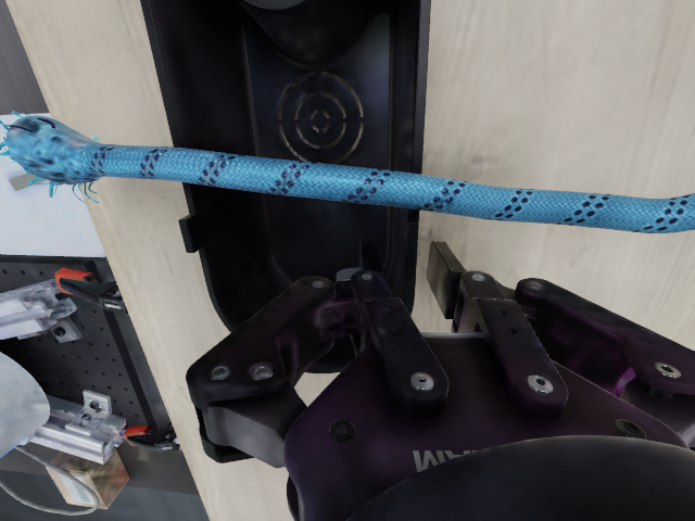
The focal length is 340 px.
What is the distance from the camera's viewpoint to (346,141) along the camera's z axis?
0.18 m

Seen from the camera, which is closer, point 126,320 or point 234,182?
point 234,182

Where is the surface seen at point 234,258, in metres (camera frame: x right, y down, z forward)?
(-0.058, -0.001, 0.173)

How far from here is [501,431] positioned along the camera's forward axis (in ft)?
0.23

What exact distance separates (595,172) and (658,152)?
2.7 cm

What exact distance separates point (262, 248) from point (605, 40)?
0.19 metres

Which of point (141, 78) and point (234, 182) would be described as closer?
point (234, 182)

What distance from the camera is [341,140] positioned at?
177 millimetres

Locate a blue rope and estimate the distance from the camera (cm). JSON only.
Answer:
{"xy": [70, 154], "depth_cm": 13.4}

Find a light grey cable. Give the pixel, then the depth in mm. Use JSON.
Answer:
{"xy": [76, 481], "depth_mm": 512}

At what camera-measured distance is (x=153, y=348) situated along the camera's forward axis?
0.26 m

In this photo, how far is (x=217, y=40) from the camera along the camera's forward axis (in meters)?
0.15

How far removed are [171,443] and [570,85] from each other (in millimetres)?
557

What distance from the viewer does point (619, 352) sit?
0.319ft

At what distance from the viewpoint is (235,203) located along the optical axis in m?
0.17

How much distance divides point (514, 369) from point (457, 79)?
0.14 m

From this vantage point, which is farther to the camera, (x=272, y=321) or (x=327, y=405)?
(x=272, y=321)

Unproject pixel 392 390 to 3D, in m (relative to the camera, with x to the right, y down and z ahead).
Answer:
(0.010, 0.029, 0.077)

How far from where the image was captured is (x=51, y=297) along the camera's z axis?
39.4cm
